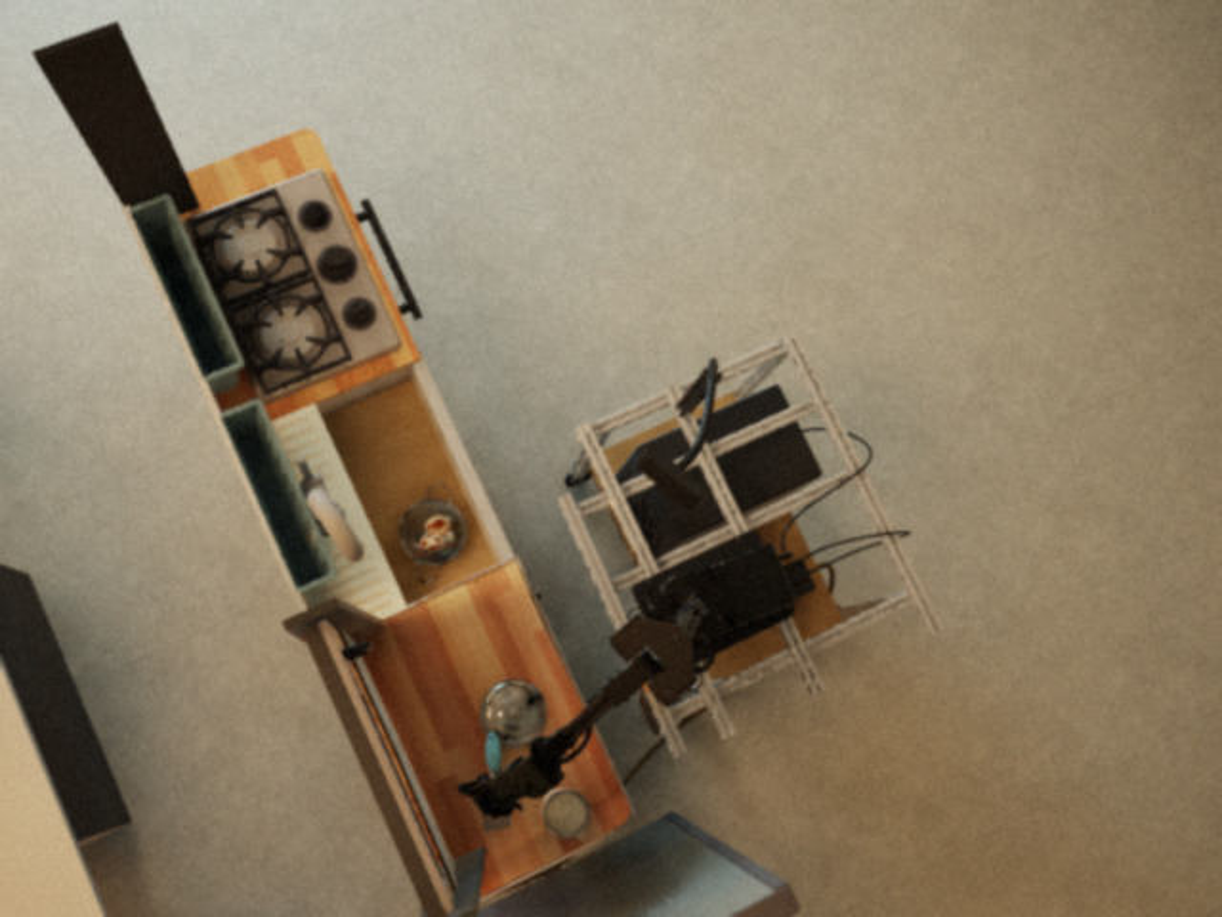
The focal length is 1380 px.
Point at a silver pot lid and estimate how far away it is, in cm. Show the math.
Pixel: (512, 703)
Endpoints: (481, 713), (547, 713)
Size in pixels = 547 - 481 = 66 px
Physical size ~ 9.1 cm
Depth = focal length * physical size / size in pixels = 1380 * 9.1 / 66 = 190.3 cm
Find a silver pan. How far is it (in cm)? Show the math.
Pixel: (409, 532)
Endpoints: (406, 552), (463, 516)
Size in pixels = sqrt((463 - 406)**2 + (552 - 516)**2) = 67 px
Physical size ~ 9.7 cm
Depth = focal length * physical size / size in pixels = 1380 * 9.7 / 67 = 199.8 cm
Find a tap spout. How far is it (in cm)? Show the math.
Pixel: (337, 526)
Endpoints: (311, 491), (360, 559)
Size in pixels = sqrt((360 - 311)**2 + (559 - 491)**2) = 84 px
Physical size ~ 10.4 cm
Depth = focal length * physical size / size in pixels = 1380 * 10.4 / 84 = 170.9 cm
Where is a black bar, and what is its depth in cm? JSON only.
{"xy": [403, 289], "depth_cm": 203.4}
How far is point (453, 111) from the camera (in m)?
2.594
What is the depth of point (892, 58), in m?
2.733
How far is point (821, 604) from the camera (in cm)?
233.5
